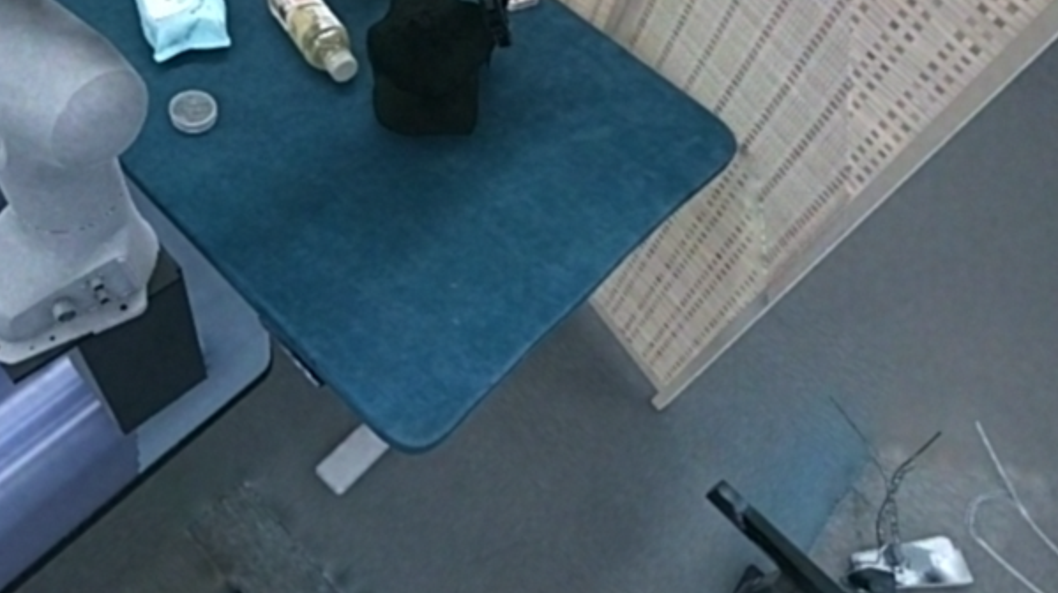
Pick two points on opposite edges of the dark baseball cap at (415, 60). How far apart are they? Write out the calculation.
True size ~ 17.6 cm
Opposite edges: (369, 60), (488, 60)
Size in the image = 488 - 369 = 119 px
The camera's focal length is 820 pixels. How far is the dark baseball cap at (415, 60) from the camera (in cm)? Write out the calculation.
Distance = focal length * true size / size in the image = 820 * 17.6 / 119 = 121.3 cm
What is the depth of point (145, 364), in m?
1.073
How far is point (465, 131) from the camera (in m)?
1.125
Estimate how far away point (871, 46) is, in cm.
101.0
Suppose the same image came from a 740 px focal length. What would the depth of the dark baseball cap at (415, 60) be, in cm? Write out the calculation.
Distance = focal length * true size / size in the image = 740 * 17.6 / 119 = 109.4 cm
